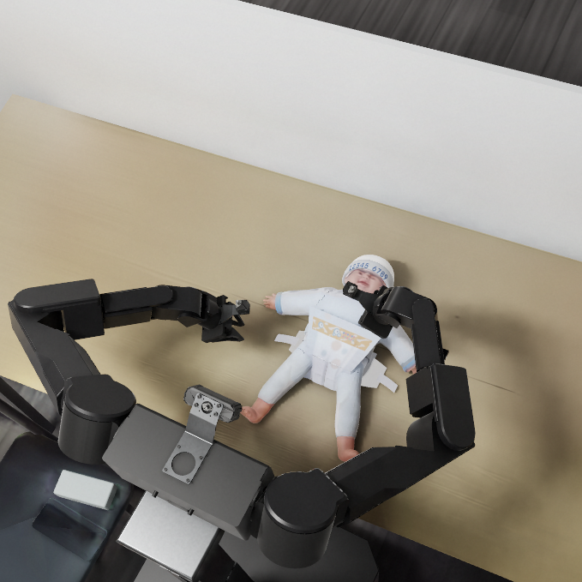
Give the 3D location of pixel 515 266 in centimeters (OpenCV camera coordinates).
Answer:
(57.8, -6.4, 206.3)

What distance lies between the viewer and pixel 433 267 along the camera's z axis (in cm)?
208.2

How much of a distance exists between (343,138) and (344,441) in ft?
2.44

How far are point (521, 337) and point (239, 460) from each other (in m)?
0.93

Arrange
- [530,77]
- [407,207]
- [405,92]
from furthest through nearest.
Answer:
[407,207]
[405,92]
[530,77]

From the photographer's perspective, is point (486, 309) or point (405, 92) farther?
point (486, 309)

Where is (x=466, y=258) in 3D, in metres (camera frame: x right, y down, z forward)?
(0.456, -0.085, 2.086)

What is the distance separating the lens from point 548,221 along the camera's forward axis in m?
1.98

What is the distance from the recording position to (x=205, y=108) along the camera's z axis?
7.056ft

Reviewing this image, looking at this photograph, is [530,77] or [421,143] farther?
[421,143]

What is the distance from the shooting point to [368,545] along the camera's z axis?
2240mm

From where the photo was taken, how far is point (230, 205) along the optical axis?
7.304ft

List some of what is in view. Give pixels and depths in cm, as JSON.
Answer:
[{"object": "white disposable diaper", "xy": [341, 353], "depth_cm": 189.5}, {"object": "white rectangular block", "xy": [80, 484], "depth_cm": 219.3}, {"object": "dark flat slab", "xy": [90, 538], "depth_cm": 215.7}]

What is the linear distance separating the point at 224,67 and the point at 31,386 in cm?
91.1

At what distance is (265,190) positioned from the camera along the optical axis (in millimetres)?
2239

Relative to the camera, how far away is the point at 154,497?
136.3 centimetres

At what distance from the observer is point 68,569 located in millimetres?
2132

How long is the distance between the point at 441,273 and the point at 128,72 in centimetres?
96.8
